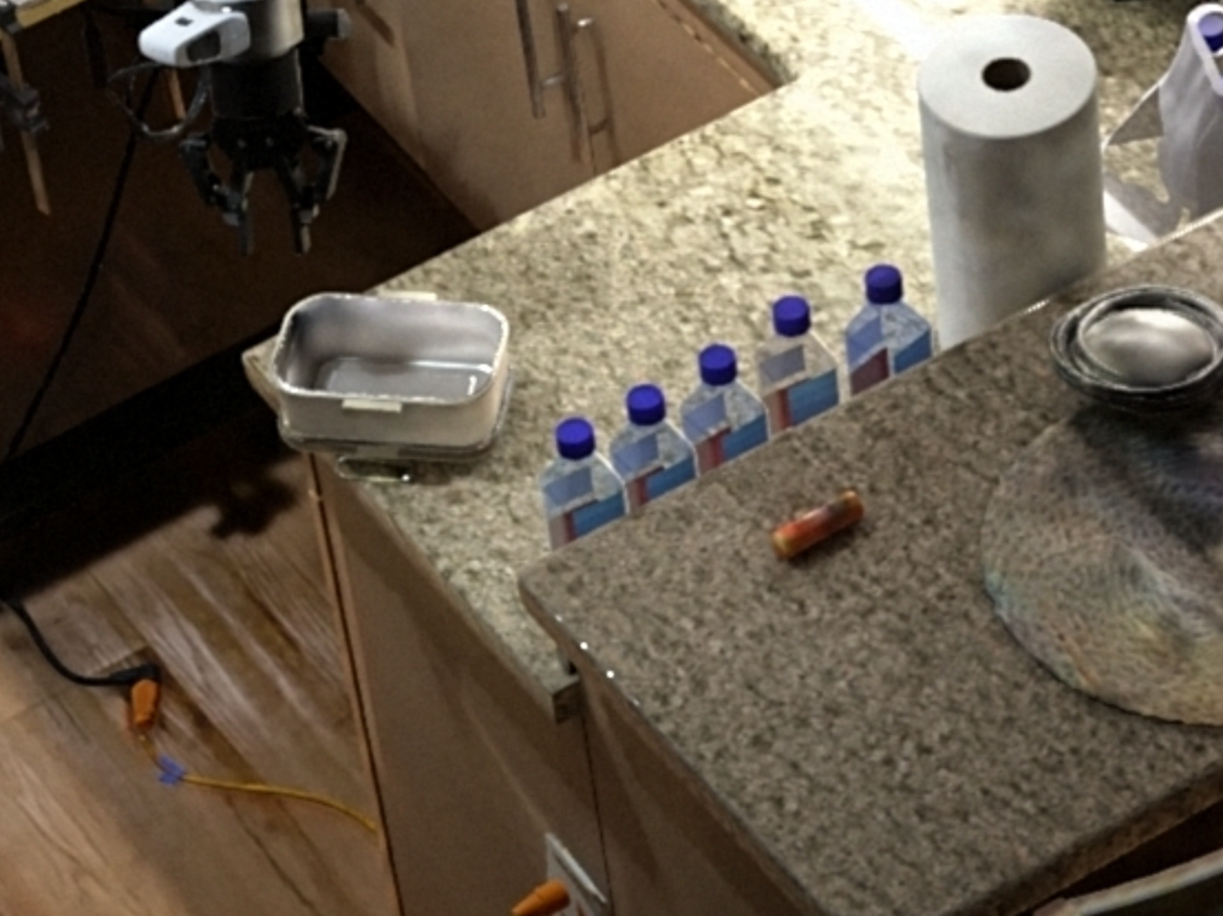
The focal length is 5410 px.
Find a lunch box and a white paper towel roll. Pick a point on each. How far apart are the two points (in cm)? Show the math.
Lunch box: at (400, 380), depth ≈ 451.2 cm
White paper towel roll: at (1034, 89), depth ≈ 429.0 cm
Offset across the image ≈ 56.0 cm
Depth offset = 451.2 - 429.0 = 22.2 cm
Distance = sqrt(offset across the image^2 + depth offset^2) = sqrt(56.0^2 + 22.2^2) = 60.2 cm
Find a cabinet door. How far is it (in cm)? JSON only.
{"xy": [619, 47], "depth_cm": 516.6}
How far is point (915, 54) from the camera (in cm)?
476.9
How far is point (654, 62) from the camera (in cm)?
510.2
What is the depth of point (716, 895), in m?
4.204
